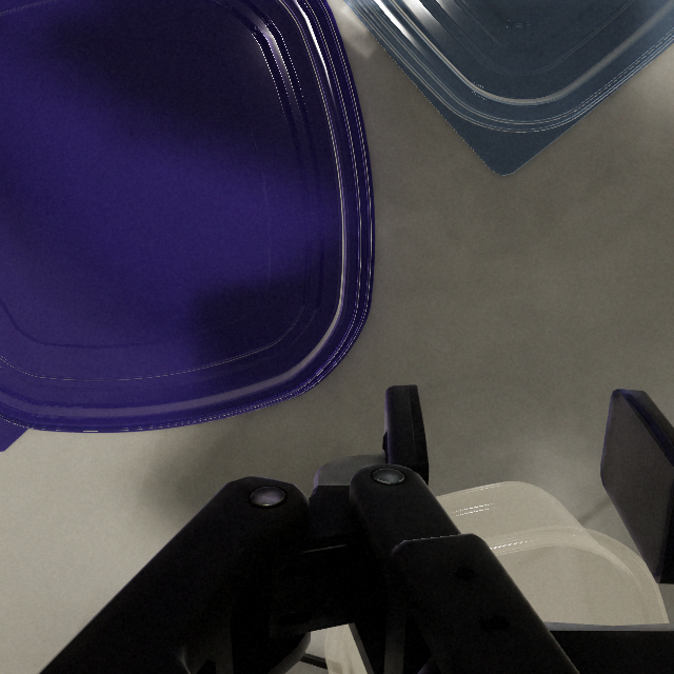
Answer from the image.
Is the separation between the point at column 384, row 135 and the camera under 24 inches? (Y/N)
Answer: Y
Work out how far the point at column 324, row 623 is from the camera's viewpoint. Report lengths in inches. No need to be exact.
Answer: around 5 inches
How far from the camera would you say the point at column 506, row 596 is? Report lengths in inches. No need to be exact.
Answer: around 3 inches
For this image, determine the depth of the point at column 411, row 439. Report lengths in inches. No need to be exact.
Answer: around 5 inches
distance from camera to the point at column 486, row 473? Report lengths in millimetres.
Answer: around 312 millimetres
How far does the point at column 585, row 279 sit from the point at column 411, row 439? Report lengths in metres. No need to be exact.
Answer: around 0.17 metres
